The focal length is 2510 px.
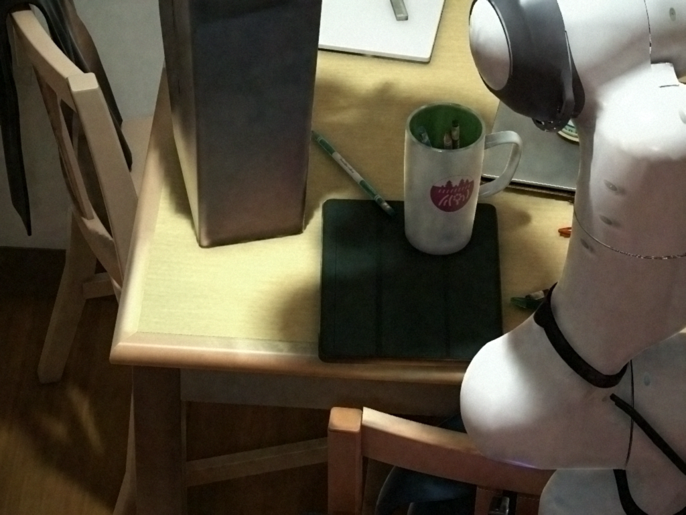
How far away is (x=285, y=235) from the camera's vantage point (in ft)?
9.04

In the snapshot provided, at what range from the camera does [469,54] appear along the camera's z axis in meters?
3.02

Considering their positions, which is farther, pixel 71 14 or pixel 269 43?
pixel 71 14

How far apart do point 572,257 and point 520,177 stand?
3.013 feet

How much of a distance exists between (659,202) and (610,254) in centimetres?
6.3

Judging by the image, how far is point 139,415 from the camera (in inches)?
106.49

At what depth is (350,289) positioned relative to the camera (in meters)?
2.67

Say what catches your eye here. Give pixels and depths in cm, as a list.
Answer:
- white mug (447, 203): 266.3 cm
- dark grey bin (216, 64): 256.1 cm
- green white pen (344, 165): 283.1 cm

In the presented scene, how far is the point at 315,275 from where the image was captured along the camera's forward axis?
8.884ft

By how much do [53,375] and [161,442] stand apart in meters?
0.93

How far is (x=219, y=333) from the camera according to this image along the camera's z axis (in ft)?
8.64

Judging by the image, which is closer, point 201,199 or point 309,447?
point 201,199

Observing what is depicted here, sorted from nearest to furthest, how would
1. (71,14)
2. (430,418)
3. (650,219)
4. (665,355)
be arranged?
(650,219) < (665,355) < (430,418) < (71,14)

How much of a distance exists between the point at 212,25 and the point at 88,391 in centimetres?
121.0

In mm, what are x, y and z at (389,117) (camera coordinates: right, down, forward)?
(54, -163, 2921)

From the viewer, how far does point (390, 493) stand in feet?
8.19

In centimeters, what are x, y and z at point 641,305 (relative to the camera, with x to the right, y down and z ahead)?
(22.3, 3.6, 187.1)

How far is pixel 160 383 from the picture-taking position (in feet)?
8.77
